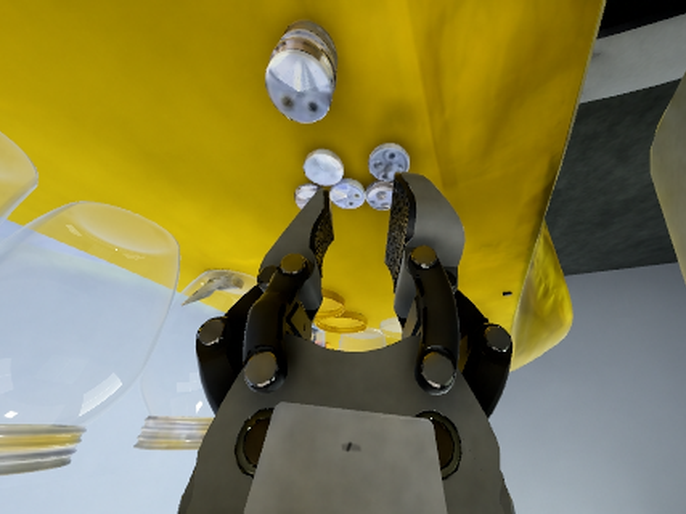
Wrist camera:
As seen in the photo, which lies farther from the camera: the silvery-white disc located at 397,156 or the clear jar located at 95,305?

The clear jar.

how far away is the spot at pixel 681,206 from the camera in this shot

0.141 meters.

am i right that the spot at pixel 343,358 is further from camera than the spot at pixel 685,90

No.

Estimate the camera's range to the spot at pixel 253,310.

0.072 meters.

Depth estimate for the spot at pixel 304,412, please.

0.064 meters.

